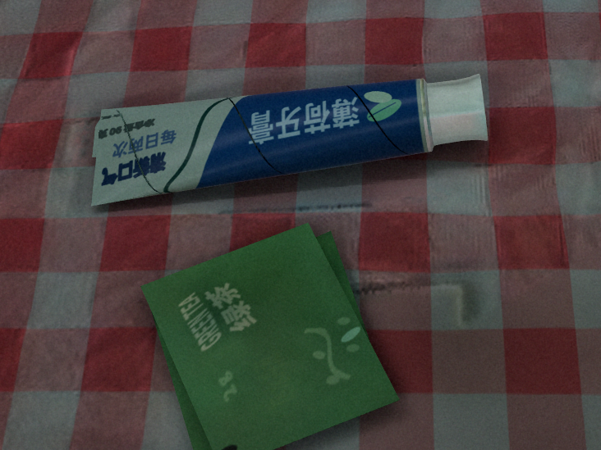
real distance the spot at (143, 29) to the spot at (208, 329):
19 cm
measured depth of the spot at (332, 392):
50 cm
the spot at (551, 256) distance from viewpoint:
53 cm
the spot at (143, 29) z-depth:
64 cm
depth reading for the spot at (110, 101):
61 cm
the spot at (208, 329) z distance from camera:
52 cm
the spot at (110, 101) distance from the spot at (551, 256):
24 cm
